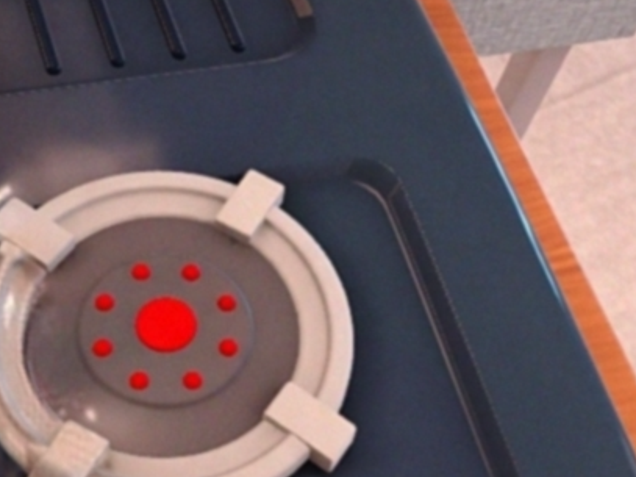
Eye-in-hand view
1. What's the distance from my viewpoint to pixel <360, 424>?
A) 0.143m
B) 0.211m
B) 0.211m
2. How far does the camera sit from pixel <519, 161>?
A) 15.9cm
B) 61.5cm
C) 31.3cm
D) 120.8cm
C) 31.3cm
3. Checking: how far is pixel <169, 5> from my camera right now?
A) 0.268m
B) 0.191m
A) 0.268m
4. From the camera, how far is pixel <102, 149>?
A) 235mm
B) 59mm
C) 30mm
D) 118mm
A) 235mm
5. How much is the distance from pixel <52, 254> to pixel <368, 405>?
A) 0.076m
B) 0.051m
A) 0.076m
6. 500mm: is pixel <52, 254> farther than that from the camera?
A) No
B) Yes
A) No
